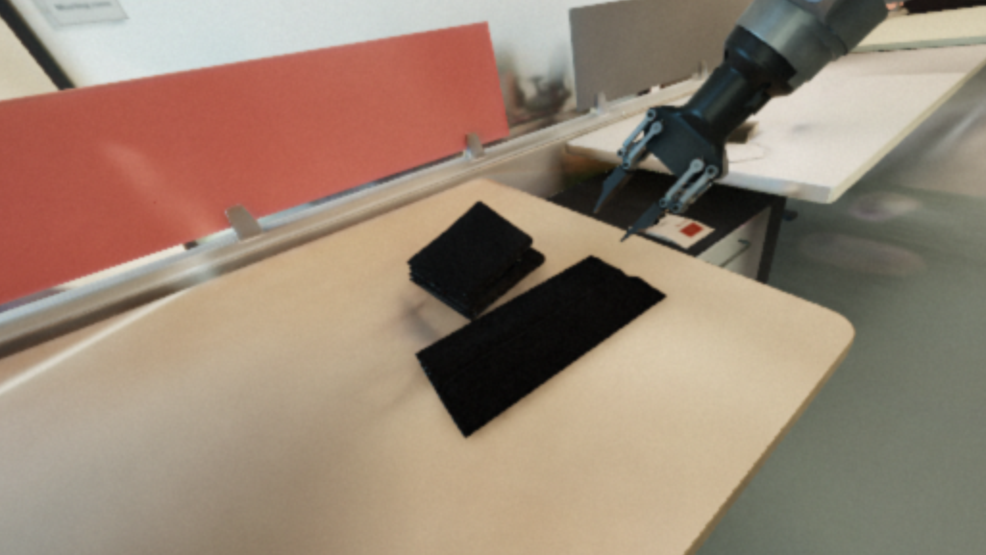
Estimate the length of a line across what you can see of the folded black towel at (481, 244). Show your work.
Real size: about 15.8 cm
Opposite edges: (432, 286), (509, 222)
Apparent size = sqrt((509 - 432)^2 + (286 - 222)^2) = 100 px
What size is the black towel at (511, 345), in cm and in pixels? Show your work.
Real size: about 30.6 cm
Opposite edges: (438, 397), (620, 270)
Apparent size = sqrt((620 - 438)^2 + (397 - 270)^2) = 222 px
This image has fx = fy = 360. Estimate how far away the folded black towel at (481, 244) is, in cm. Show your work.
Depth = focal length * real size / apparent size = 360 * 15.8 / 100 = 56.9 cm
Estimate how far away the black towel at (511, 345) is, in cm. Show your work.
Depth = focal length * real size / apparent size = 360 * 30.6 / 222 = 49.6 cm
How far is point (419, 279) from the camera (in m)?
0.589
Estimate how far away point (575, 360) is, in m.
0.413
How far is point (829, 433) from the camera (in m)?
1.001
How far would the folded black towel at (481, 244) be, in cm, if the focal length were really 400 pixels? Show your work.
Depth = focal length * real size / apparent size = 400 * 15.8 / 100 = 63.2 cm
